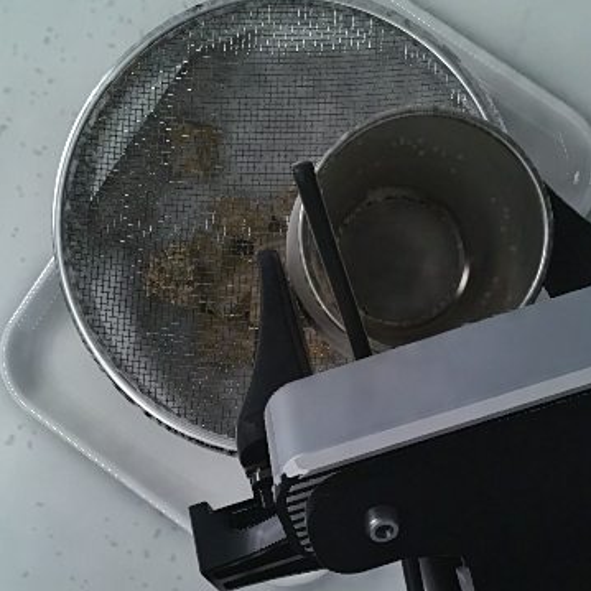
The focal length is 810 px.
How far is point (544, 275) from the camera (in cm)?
21.3
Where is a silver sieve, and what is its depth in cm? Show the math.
Position in the image: (432, 55)
Edges: (93, 358), (386, 8)
Apparent span = √((386 - 93)² + (358 - 8)²) = 456 px
Real span ≈ 18.7 cm
Depth = focal length × real span / apparent span = 810 × 18.7 / 456 = 33.2 cm
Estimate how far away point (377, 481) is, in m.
0.123
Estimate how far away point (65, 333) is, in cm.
39.7
